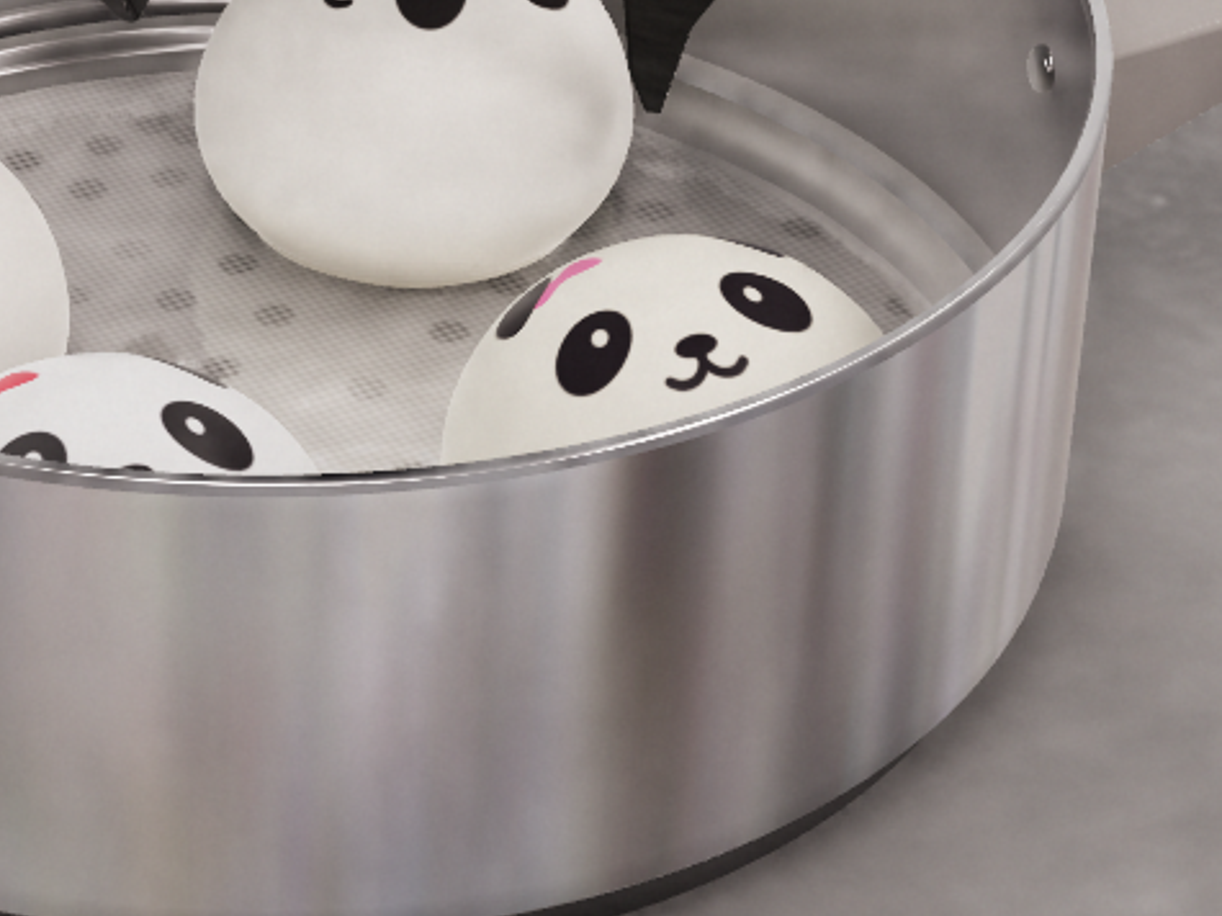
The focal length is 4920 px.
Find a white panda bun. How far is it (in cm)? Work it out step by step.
Position in the image: (361, 106)
Opposite edges: (196, 96), (632, 96)
Size in pixels = 632 − 196 = 436 px
True size ≈ 6.9 cm
Distance from the camera = focal length × true size ÷ size in pixels = 4920 × 6.9 ÷ 436 = 77.9 cm
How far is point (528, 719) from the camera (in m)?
0.626
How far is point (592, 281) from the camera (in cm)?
70.2
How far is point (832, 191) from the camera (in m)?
0.791
